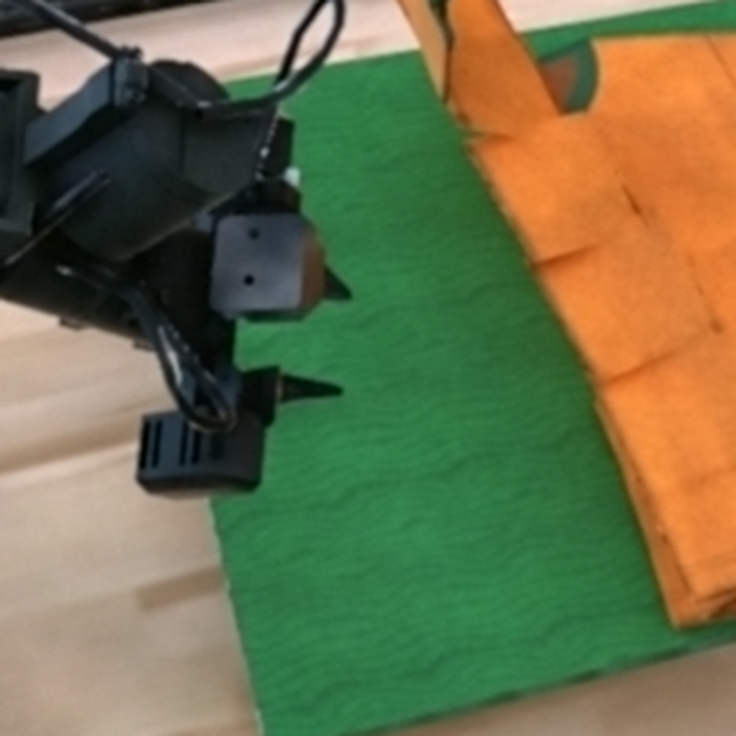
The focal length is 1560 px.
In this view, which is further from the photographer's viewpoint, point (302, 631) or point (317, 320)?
point (317, 320)

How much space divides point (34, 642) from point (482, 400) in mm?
289

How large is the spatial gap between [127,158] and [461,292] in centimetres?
38.9

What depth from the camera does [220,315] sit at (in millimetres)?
681

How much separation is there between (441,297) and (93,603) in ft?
0.883

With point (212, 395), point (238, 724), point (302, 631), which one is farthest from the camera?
point (238, 724)

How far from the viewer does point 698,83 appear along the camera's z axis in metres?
1.016

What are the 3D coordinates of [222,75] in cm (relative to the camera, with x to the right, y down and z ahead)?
(-10.2, -20.6, 111.5)

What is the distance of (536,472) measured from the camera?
2.870 ft

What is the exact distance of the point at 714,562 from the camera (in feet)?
2.573

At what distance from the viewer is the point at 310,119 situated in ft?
3.270

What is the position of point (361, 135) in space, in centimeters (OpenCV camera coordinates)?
(-0.4, -14.7, 99.2)

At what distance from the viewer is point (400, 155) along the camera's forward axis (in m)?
0.984

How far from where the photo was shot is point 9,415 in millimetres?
975

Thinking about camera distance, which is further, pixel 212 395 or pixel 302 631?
pixel 302 631

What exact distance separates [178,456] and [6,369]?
34.0 cm

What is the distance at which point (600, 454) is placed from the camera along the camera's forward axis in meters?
0.881

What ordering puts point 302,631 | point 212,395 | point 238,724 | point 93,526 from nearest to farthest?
point 212,395 → point 302,631 → point 238,724 → point 93,526

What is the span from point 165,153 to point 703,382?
368mm

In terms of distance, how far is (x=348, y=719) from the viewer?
80.1cm

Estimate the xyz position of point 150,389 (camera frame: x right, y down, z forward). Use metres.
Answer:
(-0.135, 0.014, 0.986)

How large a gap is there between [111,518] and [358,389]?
171mm

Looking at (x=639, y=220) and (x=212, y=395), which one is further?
(x=639, y=220)
